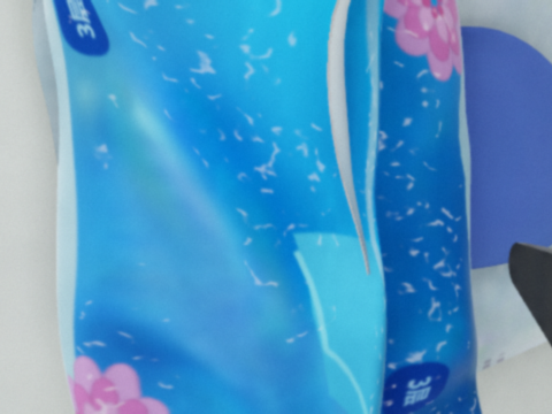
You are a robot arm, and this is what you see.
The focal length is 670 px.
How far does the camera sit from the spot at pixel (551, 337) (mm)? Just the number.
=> 108
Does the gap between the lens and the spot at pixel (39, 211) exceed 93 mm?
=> Yes
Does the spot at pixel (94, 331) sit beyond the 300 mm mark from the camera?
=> No
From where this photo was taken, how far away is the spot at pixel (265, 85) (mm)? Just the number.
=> 130
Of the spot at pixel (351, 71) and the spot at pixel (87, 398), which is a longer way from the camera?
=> spot at pixel (87, 398)
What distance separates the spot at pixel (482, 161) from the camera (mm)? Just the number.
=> 200
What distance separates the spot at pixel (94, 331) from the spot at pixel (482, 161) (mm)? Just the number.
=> 122
